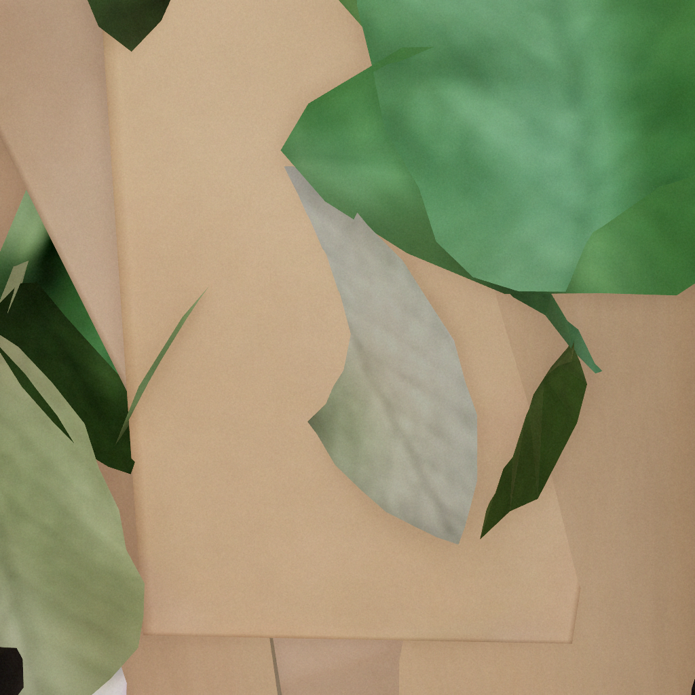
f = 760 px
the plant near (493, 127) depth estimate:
8.9 cm
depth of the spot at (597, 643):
12.7 cm
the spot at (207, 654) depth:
13.0 cm
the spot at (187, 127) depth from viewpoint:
9.9 cm
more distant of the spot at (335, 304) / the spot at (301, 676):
The spot at (301, 676)
